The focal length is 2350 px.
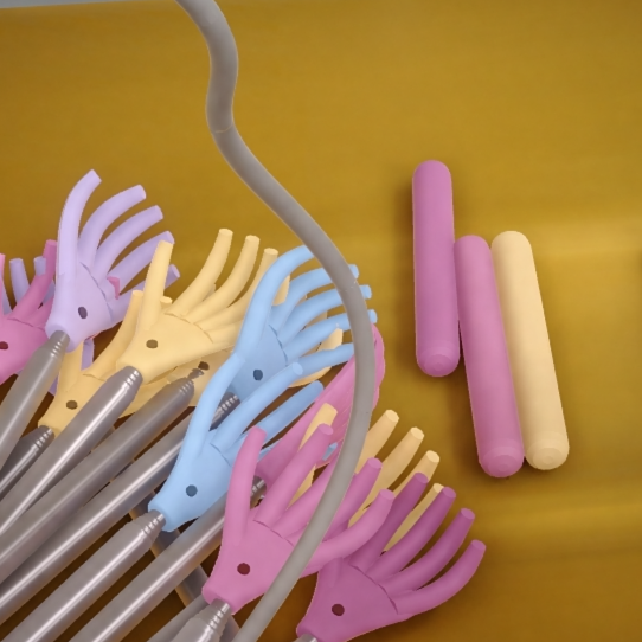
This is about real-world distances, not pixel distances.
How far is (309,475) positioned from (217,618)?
6.0cm

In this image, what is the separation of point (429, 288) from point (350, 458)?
0.261 meters

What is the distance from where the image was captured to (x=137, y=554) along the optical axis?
624 mm

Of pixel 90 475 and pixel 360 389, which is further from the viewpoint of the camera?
pixel 90 475

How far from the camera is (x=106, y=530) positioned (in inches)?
24.90

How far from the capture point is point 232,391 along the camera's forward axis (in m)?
0.669

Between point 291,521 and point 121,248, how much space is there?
136 millimetres

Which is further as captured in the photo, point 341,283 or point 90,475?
point 90,475

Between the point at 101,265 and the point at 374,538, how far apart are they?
0.136 metres

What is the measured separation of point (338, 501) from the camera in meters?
0.471

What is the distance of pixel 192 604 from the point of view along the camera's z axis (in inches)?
23.83

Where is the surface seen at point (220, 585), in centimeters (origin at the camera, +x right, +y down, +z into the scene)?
(-2.5, 6.7, 59.7)

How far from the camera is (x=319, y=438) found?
62.4 cm

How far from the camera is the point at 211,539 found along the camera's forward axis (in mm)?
624

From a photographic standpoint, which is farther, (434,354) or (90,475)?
(434,354)

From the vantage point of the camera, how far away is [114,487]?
2.092 feet

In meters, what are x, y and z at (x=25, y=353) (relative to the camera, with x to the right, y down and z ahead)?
(-0.087, 0.010, 0.688)

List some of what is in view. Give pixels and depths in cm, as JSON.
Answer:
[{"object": "grey cable", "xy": [198, 5], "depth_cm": 32.9}, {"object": "pink-headed metal rod", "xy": [352, 610], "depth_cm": 60.6}, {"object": "silver rod", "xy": [168, 402], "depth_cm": 66.8}, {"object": "lilac-headed rod", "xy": [77, 313], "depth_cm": 68.5}]
